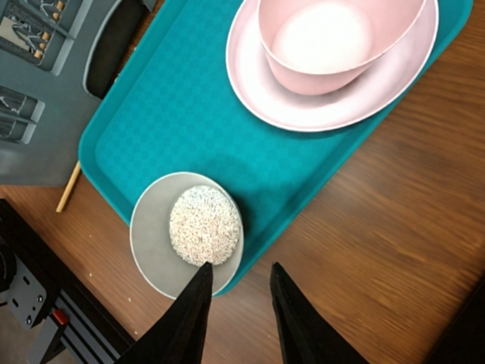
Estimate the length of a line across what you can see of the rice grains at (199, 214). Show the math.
Actual size: about 2.2 cm
Opposite edges: (196, 226), (202, 207)
Size in the image = sqrt((202 - 196)^2 + (226 - 207)^2) = 20 px
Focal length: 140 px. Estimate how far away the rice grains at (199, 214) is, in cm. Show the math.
Depth = focal length * actual size / size in the image = 140 * 2.2 / 20 = 15.4 cm
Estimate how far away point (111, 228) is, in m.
0.221
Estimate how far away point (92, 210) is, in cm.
23.1
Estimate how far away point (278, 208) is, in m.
0.165
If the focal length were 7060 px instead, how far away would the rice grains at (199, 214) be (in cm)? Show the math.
Depth = focal length * actual size / size in the image = 7060 * 2.2 / 20 = 776.6 cm
